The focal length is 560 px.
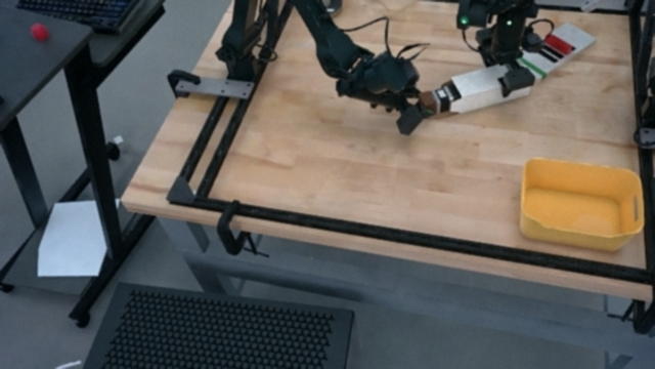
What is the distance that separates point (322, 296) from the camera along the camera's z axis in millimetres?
1929

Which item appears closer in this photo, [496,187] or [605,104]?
[496,187]

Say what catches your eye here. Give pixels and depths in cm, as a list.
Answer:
- bin [590, 203]: 106.7 cm
- dark grey desk [81, 53]: 135.1 cm
- cardboard box [481, 81]: 121.4 cm

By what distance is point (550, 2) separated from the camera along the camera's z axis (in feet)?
8.886

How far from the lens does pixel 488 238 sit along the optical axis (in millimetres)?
1050

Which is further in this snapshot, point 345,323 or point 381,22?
point 381,22

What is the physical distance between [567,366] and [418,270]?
21.45 inches

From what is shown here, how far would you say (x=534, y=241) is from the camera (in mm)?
1037

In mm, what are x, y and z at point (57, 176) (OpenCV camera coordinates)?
(-1141, -32, 2377)

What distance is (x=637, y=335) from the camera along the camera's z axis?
118.2 cm

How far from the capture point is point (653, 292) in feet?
3.035

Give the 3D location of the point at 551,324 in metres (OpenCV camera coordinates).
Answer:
(0.493, 0.308, 1.239)

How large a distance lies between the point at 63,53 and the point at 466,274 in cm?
139.1

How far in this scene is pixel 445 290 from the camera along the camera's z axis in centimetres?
128.6

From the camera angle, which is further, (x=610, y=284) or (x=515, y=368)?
(x=515, y=368)

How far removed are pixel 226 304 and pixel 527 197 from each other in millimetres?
721

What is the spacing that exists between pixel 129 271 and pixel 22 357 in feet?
1.442

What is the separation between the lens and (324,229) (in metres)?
1.092
